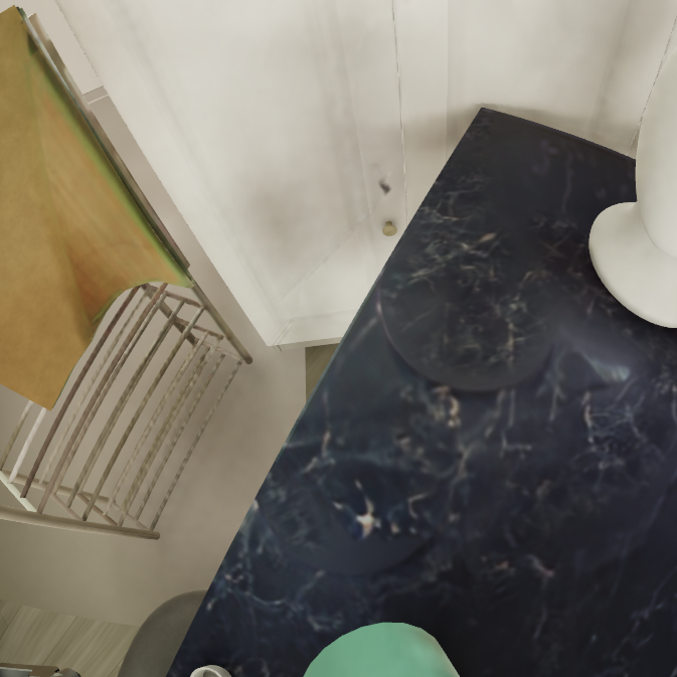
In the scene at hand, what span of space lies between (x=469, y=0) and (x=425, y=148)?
9.91 inches

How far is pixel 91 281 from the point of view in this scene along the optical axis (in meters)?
0.621

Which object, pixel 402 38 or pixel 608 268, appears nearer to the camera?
pixel 608 268

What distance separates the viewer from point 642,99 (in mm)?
502

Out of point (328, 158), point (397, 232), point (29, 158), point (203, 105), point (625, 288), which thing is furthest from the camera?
point (397, 232)

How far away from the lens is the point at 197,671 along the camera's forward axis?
27.0 cm

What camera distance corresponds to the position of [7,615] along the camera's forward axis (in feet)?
3.314

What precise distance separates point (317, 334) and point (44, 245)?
28.81 inches

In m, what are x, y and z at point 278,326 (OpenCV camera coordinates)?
(-0.150, -0.031, 1.101)

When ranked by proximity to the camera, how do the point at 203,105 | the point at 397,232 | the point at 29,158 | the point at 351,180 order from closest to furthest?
1. the point at 29,158
2. the point at 203,105
3. the point at 351,180
4. the point at 397,232

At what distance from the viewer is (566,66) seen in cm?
48.3

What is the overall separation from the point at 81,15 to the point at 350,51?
1.134ft

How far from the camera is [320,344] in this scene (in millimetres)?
1252

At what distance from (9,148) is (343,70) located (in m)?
0.435

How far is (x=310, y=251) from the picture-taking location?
856 mm

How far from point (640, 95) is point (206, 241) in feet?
2.567

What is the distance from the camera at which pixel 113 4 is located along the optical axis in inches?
15.30

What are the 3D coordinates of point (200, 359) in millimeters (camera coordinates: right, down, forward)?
(-403, 55, 1257)

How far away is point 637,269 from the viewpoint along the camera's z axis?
0.359m

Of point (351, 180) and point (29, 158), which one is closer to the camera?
point (29, 158)

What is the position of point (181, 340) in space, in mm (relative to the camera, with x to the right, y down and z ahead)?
(-352, -2, 957)

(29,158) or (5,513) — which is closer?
(29,158)

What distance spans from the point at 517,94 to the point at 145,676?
4.074 feet
